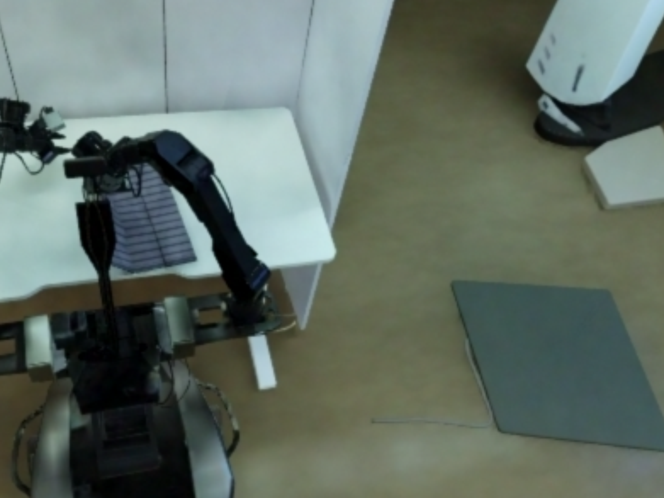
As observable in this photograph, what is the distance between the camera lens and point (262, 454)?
2368mm

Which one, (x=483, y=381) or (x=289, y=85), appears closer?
(x=289, y=85)

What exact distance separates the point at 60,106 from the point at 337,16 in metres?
0.830

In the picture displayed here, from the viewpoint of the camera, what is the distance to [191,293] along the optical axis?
2.702 meters

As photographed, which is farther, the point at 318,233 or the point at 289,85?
the point at 289,85

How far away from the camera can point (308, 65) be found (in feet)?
6.958

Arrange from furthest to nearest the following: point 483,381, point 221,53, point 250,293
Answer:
point 483,381, point 221,53, point 250,293

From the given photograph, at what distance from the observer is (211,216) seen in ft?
5.124

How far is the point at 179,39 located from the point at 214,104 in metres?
0.257

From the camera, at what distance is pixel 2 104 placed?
1758mm

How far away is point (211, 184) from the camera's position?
1.550 metres

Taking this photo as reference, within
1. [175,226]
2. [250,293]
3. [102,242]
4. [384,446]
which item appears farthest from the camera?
[384,446]

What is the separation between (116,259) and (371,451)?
114.2 cm

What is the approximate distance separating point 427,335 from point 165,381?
102.3 centimetres

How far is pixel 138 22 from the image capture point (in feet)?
6.287

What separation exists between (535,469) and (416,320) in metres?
0.692

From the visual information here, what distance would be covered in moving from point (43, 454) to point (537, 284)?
1983 millimetres

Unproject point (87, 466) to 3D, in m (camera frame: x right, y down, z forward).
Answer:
(-0.704, 0.626, 2.055)

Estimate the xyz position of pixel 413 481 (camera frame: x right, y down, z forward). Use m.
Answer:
(0.273, 0.781, 2.396)

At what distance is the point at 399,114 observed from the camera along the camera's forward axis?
3.497 meters

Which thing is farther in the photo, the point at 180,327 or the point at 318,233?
the point at 318,233

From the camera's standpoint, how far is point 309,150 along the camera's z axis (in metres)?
2.226

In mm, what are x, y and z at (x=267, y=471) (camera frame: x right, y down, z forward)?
(-211, 728, 2336)
